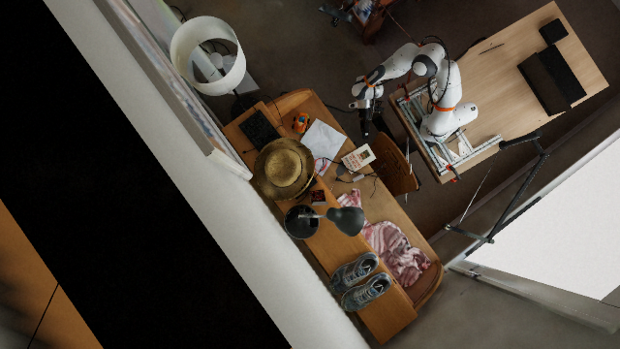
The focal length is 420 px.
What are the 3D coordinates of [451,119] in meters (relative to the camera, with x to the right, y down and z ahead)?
(0.689, -0.266, 2.053)

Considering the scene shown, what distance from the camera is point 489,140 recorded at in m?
2.448

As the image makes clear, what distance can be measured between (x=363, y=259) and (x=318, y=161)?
73.4 centimetres

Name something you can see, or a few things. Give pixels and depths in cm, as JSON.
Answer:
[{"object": "floor lamp", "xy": [202, 24], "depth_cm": 205.0}, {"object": "hat", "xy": [274, 175], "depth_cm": 189.7}, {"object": "sneaker", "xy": [358, 296], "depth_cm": 190.1}, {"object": "black keyboard", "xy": [255, 140], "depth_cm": 200.4}]

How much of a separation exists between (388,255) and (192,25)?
1.577 meters

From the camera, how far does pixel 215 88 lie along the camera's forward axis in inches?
80.07

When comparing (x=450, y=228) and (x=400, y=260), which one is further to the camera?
(x=400, y=260)

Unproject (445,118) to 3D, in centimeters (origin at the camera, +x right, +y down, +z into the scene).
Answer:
(65.3, -26.9, 204.3)

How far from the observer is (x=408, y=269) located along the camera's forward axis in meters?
2.354

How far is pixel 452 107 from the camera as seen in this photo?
201.1 cm

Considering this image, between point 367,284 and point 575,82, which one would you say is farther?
point 575,82

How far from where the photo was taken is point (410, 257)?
2.395m

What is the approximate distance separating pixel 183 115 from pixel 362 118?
1458 mm

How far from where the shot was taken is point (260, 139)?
2.008 metres

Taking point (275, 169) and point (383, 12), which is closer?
point (275, 169)

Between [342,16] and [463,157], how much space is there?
106.2 cm

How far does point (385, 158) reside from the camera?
102.49 inches

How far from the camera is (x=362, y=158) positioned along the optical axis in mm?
2445
